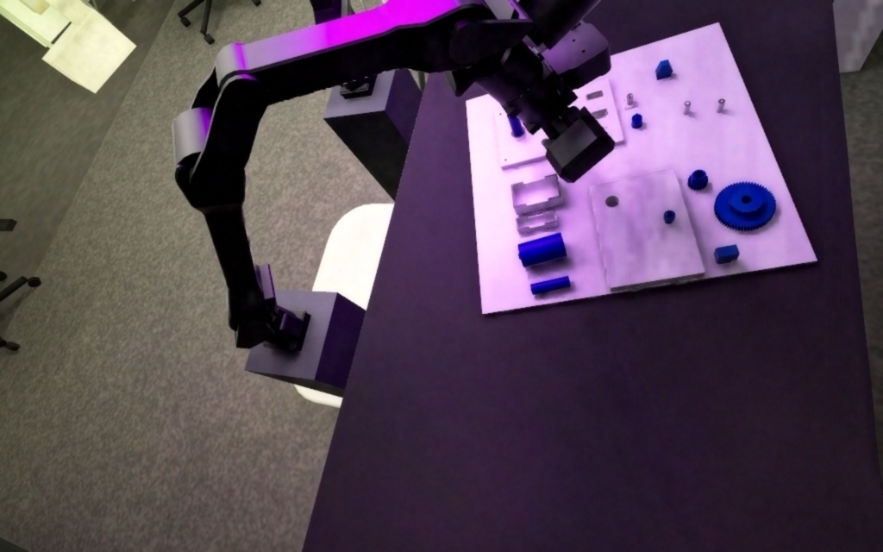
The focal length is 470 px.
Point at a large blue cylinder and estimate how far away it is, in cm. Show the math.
Location: (557, 249)
Endpoints: (519, 256), (564, 244)
Apparent size = sqrt((564 - 519)^2 + (256 - 244)^2) = 47 px
Actual size ≈ 5.9 cm
Depth = focal length * actual size / apparent size = 470 * 5.9 / 47 = 59.0 cm
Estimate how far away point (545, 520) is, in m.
0.516
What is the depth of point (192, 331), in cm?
201.7
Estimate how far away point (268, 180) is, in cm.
221.5
